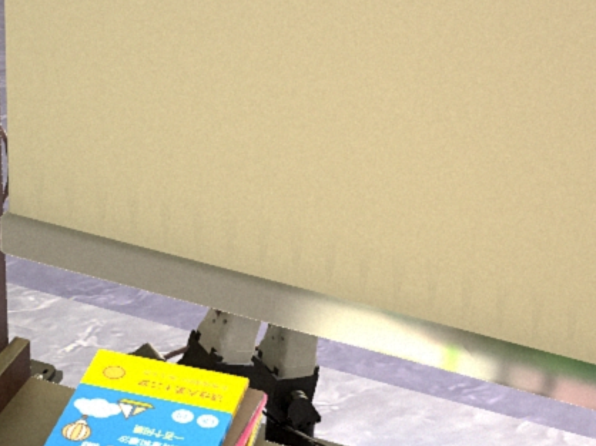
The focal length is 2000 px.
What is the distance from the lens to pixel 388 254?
4.841 feet

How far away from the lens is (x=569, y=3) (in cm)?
132.6

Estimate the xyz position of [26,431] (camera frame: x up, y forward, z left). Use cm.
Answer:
(-22.0, 211.4, 28.7)

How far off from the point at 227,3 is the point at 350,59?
96 millimetres

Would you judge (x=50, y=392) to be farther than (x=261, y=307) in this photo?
Yes

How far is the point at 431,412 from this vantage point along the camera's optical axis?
166.64 inches

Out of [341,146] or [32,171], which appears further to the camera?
[32,171]

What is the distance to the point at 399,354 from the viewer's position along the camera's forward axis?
150.4 centimetres

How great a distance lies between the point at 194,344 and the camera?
2.399 meters

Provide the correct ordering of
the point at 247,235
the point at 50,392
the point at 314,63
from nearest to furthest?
the point at 314,63
the point at 247,235
the point at 50,392

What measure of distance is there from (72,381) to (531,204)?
2.930 metres

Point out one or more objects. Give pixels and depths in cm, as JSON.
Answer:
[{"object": "brown book", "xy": [235, 428], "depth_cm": 204.9}, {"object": "blue yellow book", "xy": [139, 422], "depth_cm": 203.2}]

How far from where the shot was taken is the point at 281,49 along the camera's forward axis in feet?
4.663

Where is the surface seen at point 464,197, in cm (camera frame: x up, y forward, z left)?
(1.8, 142.9, -11.9)

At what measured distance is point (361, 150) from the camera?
1439 mm

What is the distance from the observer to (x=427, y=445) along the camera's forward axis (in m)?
4.137

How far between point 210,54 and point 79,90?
4.62 inches

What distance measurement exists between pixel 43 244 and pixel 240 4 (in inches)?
11.07
